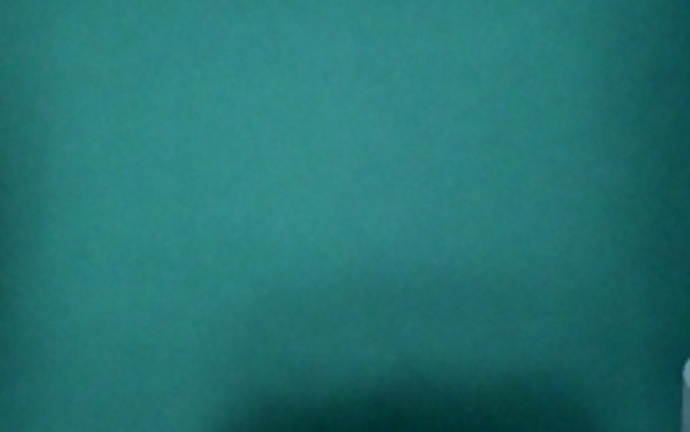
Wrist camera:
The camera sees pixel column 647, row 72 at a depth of 16.2 cm.
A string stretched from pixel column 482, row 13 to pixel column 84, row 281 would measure 5.2 cm.
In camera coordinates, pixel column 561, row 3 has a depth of 15.9 cm.
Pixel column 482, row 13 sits 15.9 cm from the camera.
